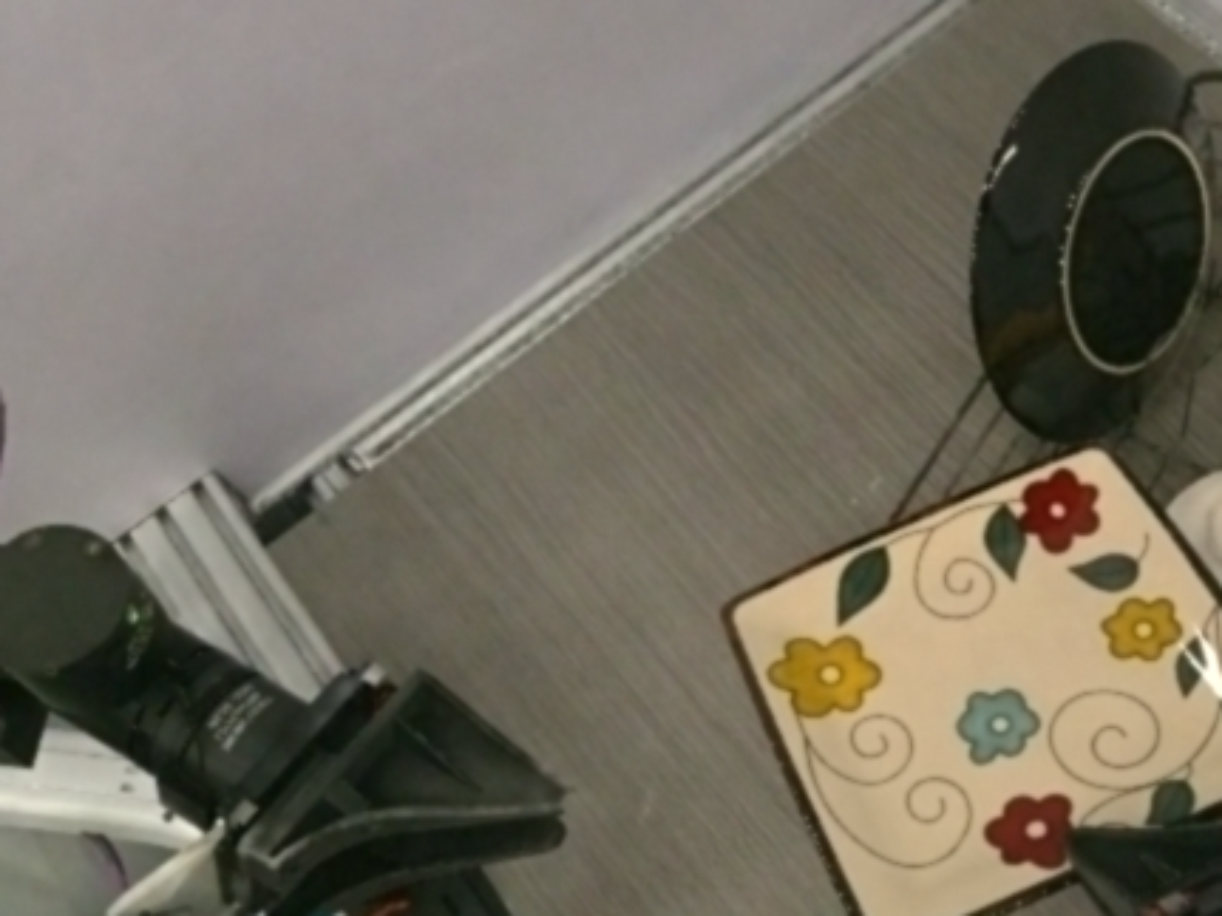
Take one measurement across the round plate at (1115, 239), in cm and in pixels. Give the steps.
Real span ~ 21.7 cm
Edge pixels: (1003, 405), (1172, 62)
Span in the image = sqrt((1172 - 1003)**2 + (405 - 62)**2) = 382 px
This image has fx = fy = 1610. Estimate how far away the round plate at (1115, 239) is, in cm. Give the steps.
Distance from the camera = focal length * real span / span in the image = 1610 * 21.7 / 382 = 91.5 cm
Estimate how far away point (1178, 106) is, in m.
0.902
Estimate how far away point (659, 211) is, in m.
1.189
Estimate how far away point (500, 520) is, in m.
1.057
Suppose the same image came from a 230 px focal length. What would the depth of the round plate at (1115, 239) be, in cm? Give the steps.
Distance from the camera = focal length * real span / span in the image = 230 * 21.7 / 382 = 13.1 cm
